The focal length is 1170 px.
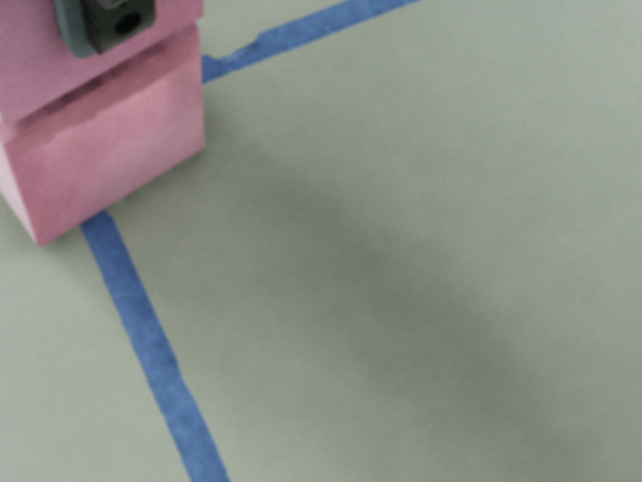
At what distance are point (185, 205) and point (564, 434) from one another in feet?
0.41

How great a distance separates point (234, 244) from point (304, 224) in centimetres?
2.2

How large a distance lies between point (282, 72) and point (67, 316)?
0.339ft

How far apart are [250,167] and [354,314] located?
0.06m

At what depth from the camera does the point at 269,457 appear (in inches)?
12.37

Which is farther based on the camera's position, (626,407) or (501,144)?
(501,144)

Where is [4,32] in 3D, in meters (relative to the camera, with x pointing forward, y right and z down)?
(0.241, -0.067, -0.044)

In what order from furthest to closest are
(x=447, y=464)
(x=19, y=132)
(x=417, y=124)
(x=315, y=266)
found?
1. (x=417, y=124)
2. (x=315, y=266)
3. (x=447, y=464)
4. (x=19, y=132)

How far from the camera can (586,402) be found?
327mm

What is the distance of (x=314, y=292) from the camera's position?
33.5 centimetres

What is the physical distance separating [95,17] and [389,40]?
154 millimetres

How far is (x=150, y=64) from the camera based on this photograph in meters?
0.29

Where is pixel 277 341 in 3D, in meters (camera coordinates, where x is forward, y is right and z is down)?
(0.328, -0.012, 0.028)

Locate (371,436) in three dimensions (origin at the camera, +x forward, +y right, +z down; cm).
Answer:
(31.9, 1.3, 5.3)

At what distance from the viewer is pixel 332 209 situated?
1.139 feet

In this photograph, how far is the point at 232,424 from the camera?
317mm

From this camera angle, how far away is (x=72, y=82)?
0.27m

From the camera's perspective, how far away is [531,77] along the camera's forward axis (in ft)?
1.22

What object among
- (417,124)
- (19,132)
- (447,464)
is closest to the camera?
(19,132)

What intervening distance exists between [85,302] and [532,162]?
14.0 cm

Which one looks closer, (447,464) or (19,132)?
(19,132)

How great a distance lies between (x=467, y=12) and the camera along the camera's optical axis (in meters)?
0.38

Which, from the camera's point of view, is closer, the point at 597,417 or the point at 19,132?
the point at 19,132
